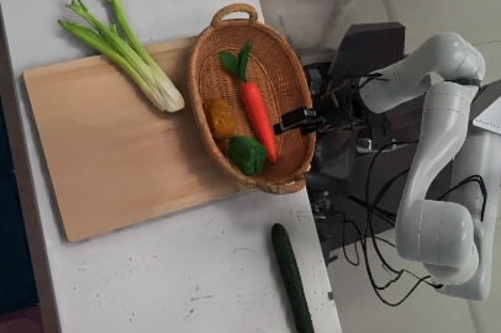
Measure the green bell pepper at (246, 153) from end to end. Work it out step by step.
Real size ≈ 9.0 cm
Opposite edges: (230, 138), (261, 168)
Size in the image = sqrt((261 - 230)^2 + (168 - 138)^2) = 43 px
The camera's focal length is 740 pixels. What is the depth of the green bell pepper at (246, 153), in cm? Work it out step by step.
Depth = focal length * real size / size in the image = 740 * 9.0 / 43 = 154.9 cm
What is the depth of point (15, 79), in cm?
149.6
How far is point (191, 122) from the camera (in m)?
1.589
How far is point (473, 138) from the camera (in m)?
1.512
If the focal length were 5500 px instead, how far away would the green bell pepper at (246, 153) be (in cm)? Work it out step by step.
Depth = focal length * real size / size in the image = 5500 * 9.0 / 43 = 1151.2 cm
